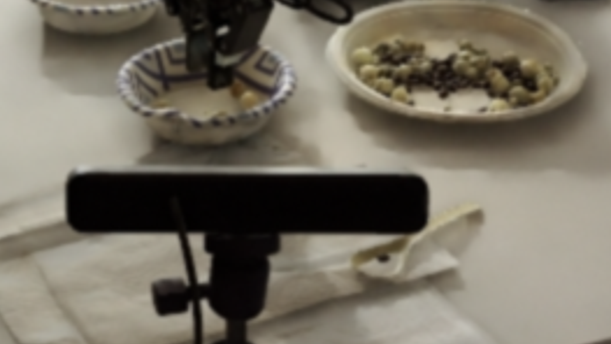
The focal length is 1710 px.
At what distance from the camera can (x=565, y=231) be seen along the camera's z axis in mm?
1303

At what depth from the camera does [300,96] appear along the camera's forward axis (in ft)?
4.810

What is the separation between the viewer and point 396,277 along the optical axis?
4.056 feet

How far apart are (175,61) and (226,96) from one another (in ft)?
0.178

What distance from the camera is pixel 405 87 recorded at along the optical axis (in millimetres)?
1468

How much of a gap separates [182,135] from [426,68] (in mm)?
242

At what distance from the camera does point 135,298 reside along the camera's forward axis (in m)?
1.211

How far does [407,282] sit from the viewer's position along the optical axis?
1.240 meters

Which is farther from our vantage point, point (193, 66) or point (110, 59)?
point (110, 59)

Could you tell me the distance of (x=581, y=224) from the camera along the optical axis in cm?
131.2

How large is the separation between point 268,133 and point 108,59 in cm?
19.4

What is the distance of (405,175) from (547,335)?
0.420 m

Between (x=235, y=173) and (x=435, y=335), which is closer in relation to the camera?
(x=235, y=173)

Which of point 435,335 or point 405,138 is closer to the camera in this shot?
point 435,335

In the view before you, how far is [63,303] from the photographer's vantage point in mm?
1204

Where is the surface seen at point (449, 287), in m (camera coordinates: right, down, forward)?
(0.104, 0.083, 1.239)

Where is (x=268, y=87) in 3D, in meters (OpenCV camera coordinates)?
(-0.032, -0.072, 1.448)

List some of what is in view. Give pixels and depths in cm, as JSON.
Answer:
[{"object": "white plate", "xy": [498, 19], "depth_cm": 156.8}, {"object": "cream spoon", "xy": [444, 217], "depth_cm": 129.8}]
